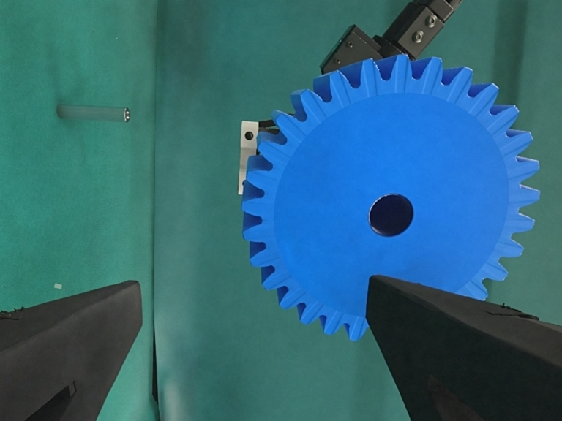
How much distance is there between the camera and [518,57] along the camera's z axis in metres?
0.619

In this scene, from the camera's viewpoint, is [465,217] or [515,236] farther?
[515,236]

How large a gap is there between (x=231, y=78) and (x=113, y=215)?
11.56 inches

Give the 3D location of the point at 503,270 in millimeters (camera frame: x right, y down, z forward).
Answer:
(76, 21, 132)

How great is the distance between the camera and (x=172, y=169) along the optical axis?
1.886 ft

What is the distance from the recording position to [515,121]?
630 mm

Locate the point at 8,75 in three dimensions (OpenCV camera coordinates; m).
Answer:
(-0.171, -0.085, 0.225)

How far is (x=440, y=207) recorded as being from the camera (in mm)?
124

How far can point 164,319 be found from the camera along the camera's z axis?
59.8 cm

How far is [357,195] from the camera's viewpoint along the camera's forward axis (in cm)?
12.0

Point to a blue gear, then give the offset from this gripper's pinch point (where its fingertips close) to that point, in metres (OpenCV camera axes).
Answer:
(344,189), offset (0.025, -0.026, 0.039)

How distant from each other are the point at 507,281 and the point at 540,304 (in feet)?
0.245

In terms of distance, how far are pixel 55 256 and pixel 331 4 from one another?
0.530 meters

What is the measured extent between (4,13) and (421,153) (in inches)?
10.11

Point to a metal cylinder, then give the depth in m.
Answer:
(67, 109), 0.283 m

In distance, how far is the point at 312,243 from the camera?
124 millimetres

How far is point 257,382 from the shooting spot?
64.5 centimetres

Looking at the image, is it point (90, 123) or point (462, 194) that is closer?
point (462, 194)
